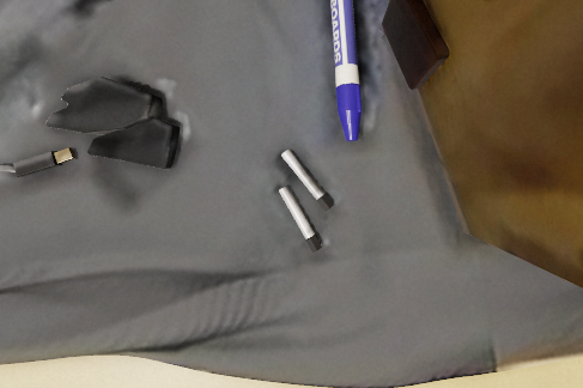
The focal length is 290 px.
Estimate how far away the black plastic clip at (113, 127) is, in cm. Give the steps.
True size ≈ 4.6 cm
Edge pixels: (104, 157), (128, 85)
Size in the image = √((128 − 104)² + (157 − 85)²) = 76 px
Distance from the camera = focal length × true size / size in the image = 290 × 4.6 / 76 = 17.6 cm
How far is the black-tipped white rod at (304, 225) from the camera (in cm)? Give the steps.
True size ≈ 4.4 cm
Edge pixels: (283, 186), (317, 250)
Size in the image = √((317 − 283)² + (250 − 186)²) = 72 px
Distance from the camera = focal length × true size / size in the image = 290 × 4.4 / 72 = 17.7 cm
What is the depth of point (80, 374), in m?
0.180
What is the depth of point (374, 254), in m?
0.180
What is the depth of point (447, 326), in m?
0.181
